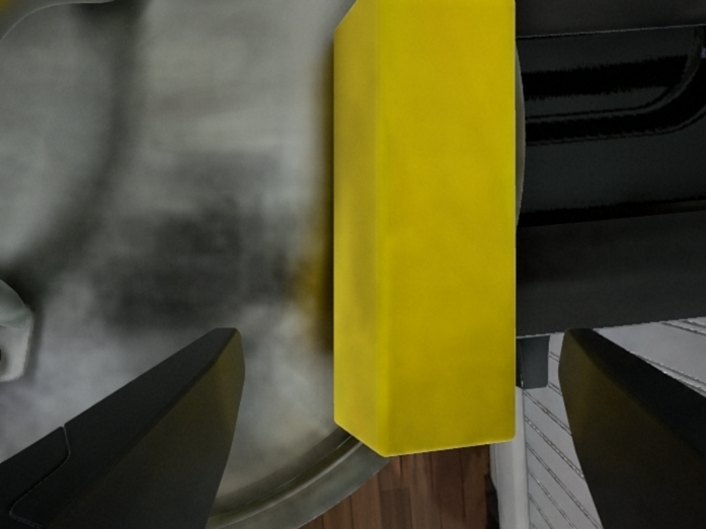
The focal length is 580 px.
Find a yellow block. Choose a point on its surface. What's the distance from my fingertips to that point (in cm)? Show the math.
Where the fingertips would meet: at (401, 354), depth ≈ 10.4 cm
Yellow block: at (396, 150), depth ≈ 9.7 cm
Forward = object depth − fingertip depth = 9.7 − 10.4 = -0.7 cm
Right of the fingertips ≈ -0.1 cm
Down from the fingertips ≈ -3.5 cm
Total distance = √(forward² + right² + down²) = √((-0.7)² + (-0.1)² + (-3.5)²) = 3.6 cm
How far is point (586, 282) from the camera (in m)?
0.14
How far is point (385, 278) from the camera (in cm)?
9.7
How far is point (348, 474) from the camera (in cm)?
13.4
